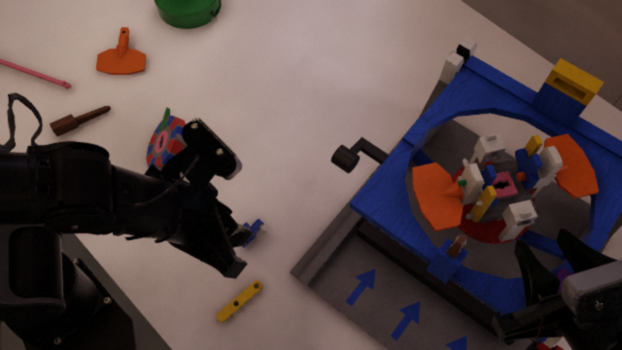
how far the spot at pixel (x=366, y=44) from the operating rod seen at (x=18, y=68)
I need it in centimeters.
55.0 cm

Next: the spot at pixel (x=218, y=224) or the blade seen at (x=131, y=60), which is closer to the camera?
the spot at pixel (x=218, y=224)

Figure out whether the link seen at (x=227, y=313) or the operating rod seen at (x=18, y=68) is nearer the camera.
the link

Calculate the distance from the hub seen at (x=452, y=201) to the link seen at (x=227, y=313). I need it in centimeters.
31.9 cm

camera to the spot at pixel (x=418, y=21) longer than camera to the spot at pixel (x=231, y=265)?
yes

How far off is the hub seen at (x=452, y=201) from whoever took this picture, in centimeters?
61.3 cm

Say the depth of the spot at pixel (x=268, y=26). I need it in centimeters.
95.6 cm

Which of the spot at pixel (x=541, y=277) and the spot at pixel (x=366, y=44) is the camera farther from?
the spot at pixel (x=366, y=44)

